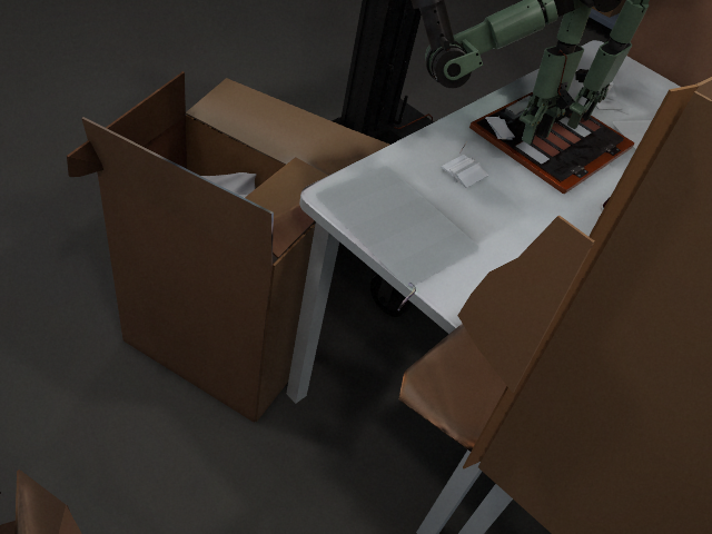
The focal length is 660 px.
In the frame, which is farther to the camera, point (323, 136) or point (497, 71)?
point (497, 71)

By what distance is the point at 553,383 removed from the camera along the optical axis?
777 mm

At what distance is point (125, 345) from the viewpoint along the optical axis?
6.094ft

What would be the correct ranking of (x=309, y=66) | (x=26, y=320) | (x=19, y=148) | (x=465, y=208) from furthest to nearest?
(x=309, y=66)
(x=19, y=148)
(x=26, y=320)
(x=465, y=208)

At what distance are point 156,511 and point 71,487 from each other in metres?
0.209

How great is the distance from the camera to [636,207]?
60.5 cm

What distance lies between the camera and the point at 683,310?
0.618 m

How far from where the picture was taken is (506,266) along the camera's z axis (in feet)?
2.352

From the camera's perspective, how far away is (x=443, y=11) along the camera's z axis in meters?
1.168

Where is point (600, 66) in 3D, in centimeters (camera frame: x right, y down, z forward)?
(53.1, -43.7, 144.3)

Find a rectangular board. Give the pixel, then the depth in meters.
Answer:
[600, 154], 1.535 meters

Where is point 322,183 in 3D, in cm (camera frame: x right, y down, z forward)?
(-6.8, -16.7, 132.2)

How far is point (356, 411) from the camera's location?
1.841 meters

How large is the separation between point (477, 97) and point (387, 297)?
4.720 feet

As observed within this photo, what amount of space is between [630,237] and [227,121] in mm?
1173

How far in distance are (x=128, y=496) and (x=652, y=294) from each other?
4.467 feet

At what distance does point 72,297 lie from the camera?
1935mm

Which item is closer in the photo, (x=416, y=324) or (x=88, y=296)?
(x=88, y=296)
